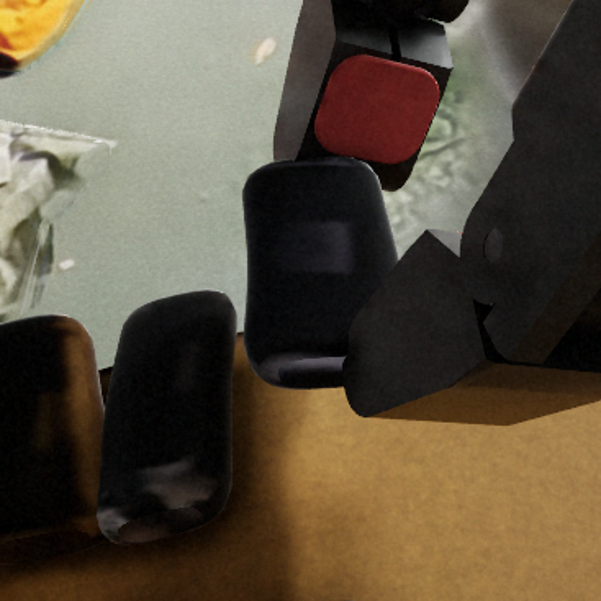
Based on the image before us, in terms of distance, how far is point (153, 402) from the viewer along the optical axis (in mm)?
243

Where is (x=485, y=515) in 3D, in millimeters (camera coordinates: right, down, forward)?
(50, 58, 237)

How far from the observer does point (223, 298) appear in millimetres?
278

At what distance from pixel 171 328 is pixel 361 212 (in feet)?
0.236

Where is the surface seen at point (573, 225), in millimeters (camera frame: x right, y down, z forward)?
(43, -12, 134)

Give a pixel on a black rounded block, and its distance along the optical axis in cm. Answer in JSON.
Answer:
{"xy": [295, 233], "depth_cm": 23.0}

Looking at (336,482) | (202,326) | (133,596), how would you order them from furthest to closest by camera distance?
(202,326) → (336,482) → (133,596)

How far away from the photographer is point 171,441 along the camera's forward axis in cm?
23.2

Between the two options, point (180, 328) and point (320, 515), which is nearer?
point (320, 515)

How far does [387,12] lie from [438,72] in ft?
0.075

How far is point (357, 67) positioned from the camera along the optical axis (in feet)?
0.771

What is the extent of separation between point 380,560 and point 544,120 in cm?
13.2

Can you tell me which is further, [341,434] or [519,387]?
[341,434]

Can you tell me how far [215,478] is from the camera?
0.226 metres

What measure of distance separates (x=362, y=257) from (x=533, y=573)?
0.304ft

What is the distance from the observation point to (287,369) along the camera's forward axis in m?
0.207

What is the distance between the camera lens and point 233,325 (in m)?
0.276

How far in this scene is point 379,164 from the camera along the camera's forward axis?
258 mm
